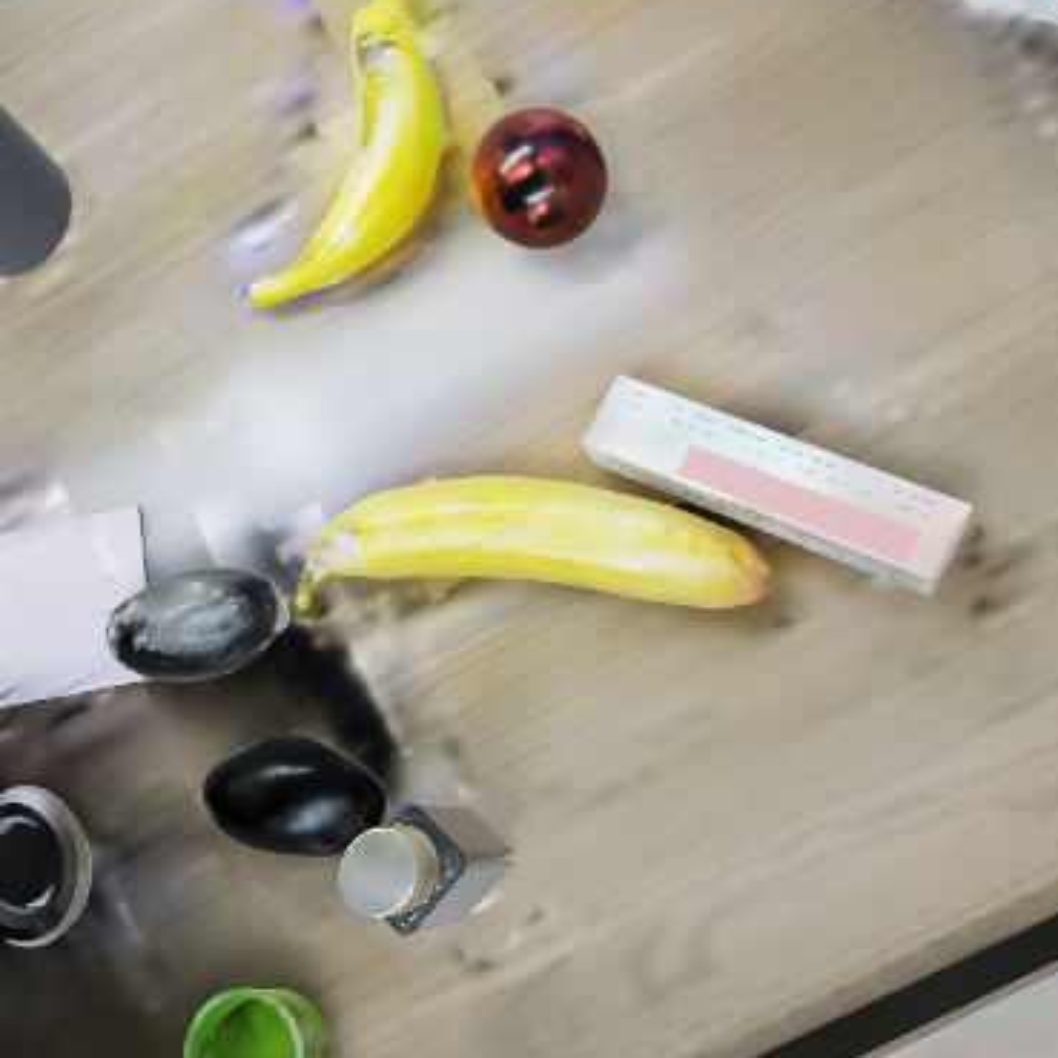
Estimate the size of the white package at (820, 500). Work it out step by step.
Actual size ≈ 14.3 cm
Opposite edges: (597, 413), (954, 552)
Size in the image = sqrt((954 - 597)^2 + (552 - 413)^2) = 383 px
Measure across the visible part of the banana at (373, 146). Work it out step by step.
Actual size ≈ 11.6 cm
Opposite edges: (311, 289), (418, 44)
Size in the image = sqrt((418 - 311)^2 + (289 - 44)^2) = 267 px
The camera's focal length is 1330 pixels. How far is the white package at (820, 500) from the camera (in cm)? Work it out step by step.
Depth = focal length * actual size / size in the image = 1330 * 14.3 / 383 = 49.7 cm
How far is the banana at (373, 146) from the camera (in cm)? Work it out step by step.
Depth = focal length * actual size / size in the image = 1330 * 11.6 / 267 = 57.8 cm
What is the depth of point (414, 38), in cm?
60.5
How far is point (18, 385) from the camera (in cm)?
62.0
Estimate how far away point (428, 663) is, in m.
0.55
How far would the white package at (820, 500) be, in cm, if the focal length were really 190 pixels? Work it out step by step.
Depth = focal length * actual size / size in the image = 190 * 14.3 / 383 = 7.1 cm
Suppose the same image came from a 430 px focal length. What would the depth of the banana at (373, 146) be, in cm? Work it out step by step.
Depth = focal length * actual size / size in the image = 430 * 11.6 / 267 = 18.7 cm
